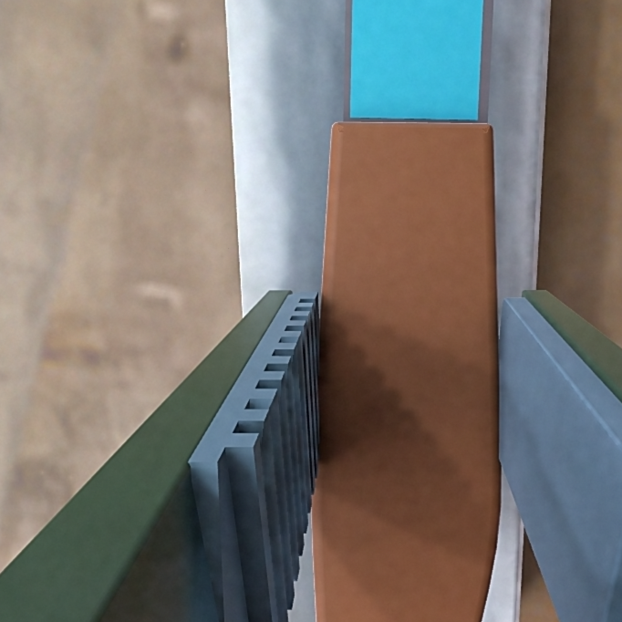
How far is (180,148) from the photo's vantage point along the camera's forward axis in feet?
0.486

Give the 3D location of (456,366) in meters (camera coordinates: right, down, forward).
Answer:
(0.021, 0.008, 0.076)

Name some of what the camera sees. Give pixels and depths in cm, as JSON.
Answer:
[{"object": "brown-handled knife", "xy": [400, 574], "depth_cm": 7.6}]

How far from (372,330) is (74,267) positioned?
10.1 cm

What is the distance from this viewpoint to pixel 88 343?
151 millimetres

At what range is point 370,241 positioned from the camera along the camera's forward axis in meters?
0.079

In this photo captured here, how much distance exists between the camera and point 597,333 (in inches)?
2.28

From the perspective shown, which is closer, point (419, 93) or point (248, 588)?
point (248, 588)

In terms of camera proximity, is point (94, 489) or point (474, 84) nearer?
point (94, 489)

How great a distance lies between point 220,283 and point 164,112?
43 mm

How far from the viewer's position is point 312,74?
112 millimetres

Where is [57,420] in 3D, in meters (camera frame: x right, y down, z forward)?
(-0.067, 0.031, 0.152)

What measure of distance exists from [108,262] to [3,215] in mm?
29

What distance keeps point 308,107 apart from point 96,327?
0.080m

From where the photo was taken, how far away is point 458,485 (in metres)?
0.076

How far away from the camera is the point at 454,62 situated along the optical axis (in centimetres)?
8.1

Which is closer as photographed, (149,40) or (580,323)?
(580,323)

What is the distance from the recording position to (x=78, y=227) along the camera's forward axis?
5.97 inches
